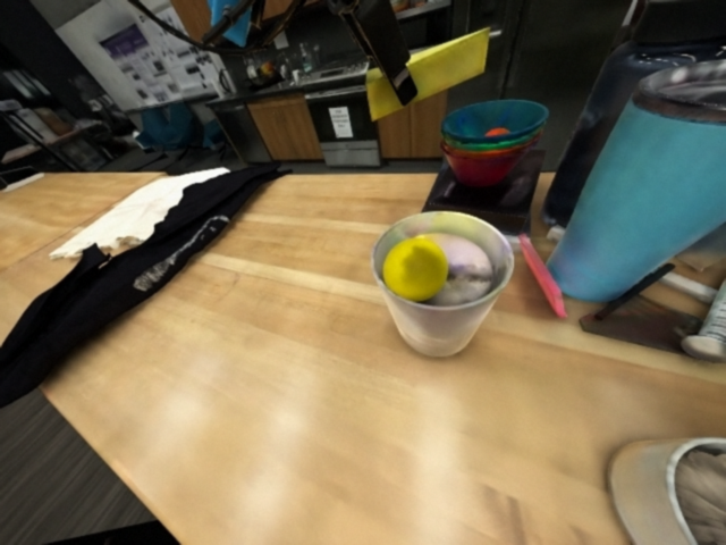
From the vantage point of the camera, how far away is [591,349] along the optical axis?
0.21m

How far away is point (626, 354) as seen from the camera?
205 mm

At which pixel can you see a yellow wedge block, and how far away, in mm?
(466, 55), 270 mm

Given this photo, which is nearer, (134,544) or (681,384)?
(681,384)

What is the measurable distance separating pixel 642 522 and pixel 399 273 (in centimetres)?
20.3

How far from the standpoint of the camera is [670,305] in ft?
0.73

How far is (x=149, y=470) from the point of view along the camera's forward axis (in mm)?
227

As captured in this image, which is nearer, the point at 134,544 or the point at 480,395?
the point at 480,395

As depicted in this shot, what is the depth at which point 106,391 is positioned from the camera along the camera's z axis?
29.8 centimetres

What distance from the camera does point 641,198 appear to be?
15.7cm

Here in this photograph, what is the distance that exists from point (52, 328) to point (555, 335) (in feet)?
2.33

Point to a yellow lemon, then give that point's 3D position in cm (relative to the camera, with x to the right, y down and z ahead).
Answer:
(424, 265), at (3.8, -0.5, 13.7)

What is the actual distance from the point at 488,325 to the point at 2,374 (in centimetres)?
68.1

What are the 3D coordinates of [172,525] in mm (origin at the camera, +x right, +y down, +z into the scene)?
(-167, 221, 196)

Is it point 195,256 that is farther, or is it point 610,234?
point 195,256

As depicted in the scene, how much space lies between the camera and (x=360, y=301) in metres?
0.30

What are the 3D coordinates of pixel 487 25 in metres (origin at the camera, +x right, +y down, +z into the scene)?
(0.818, -1.624, 1.473)

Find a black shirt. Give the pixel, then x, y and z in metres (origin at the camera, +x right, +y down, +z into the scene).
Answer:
(40, 329), at (-0.531, 0.094, 0.368)

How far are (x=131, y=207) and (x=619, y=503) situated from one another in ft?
3.63

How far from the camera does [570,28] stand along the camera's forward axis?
1.32m

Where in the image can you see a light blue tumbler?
(619, 239)

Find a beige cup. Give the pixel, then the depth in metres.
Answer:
(424, 336), 0.188 metres
